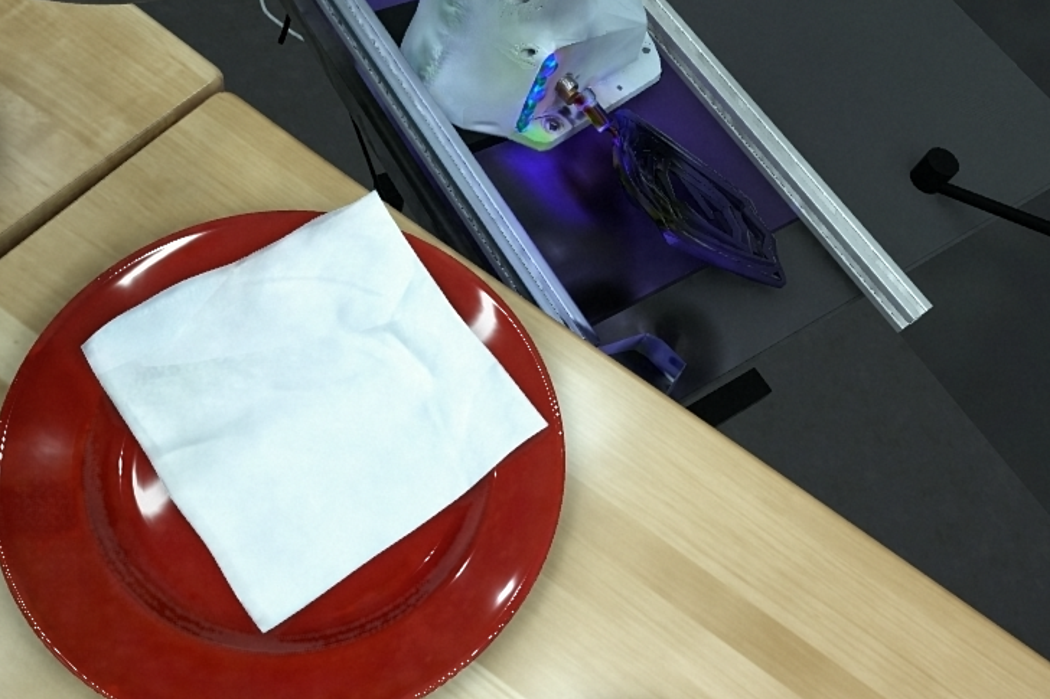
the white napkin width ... 0.162 m
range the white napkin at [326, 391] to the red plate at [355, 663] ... 0.134 m
